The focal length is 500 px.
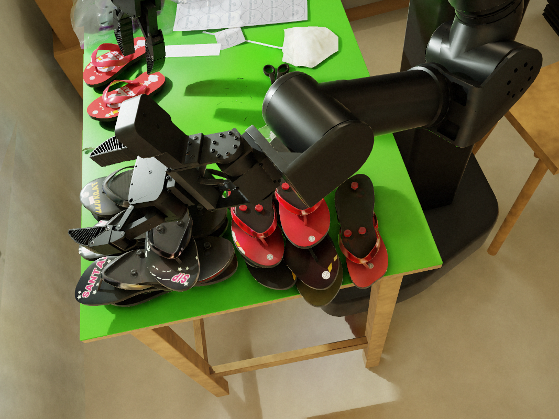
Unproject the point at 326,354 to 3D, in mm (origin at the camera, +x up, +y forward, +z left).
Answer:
(-396, 1353, -128)

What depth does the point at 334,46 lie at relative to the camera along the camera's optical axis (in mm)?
1030

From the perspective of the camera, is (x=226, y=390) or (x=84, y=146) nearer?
(x=84, y=146)

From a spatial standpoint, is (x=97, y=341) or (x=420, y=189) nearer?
(x=420, y=189)

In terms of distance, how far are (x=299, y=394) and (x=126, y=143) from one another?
1.241 m

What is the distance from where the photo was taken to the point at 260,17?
3.617ft

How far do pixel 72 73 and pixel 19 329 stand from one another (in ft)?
3.544

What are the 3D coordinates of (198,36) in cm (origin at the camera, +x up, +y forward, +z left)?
(38.7, 110.3, 18.2)

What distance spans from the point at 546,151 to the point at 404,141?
0.365 metres

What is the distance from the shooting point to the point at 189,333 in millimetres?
1657

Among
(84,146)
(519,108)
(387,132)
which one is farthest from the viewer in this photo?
(519,108)

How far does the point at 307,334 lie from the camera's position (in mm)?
1613

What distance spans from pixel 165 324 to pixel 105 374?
98.8 centimetres

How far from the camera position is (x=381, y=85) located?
570 mm

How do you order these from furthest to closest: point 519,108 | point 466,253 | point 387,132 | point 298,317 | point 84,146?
point 298,317 > point 466,253 > point 519,108 > point 84,146 > point 387,132

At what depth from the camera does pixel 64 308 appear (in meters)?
1.604

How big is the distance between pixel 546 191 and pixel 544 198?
0.032 meters

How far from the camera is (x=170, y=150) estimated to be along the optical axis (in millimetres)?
505

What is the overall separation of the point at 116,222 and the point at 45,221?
95.7cm

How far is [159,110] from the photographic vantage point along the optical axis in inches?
19.70

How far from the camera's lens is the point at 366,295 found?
1.377 m

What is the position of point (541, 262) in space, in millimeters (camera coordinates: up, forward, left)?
(-172, 1647, -857)

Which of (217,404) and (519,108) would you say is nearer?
(519,108)
